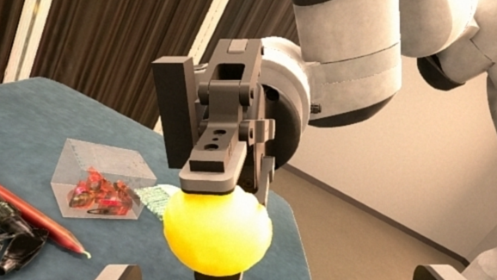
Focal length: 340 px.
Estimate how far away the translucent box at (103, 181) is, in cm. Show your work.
Physical size ≈ 10.8 cm
Edges: (97, 217), (110, 146)
Apparent size = √((110 − 97)² + (217 − 146)²) = 72 px
Depth = focal length × physical size ÷ apparent size = 340 × 10.8 ÷ 72 = 51.0 cm
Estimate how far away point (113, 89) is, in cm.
110.0
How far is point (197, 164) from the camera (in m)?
0.136
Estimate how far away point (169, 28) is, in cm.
114.9
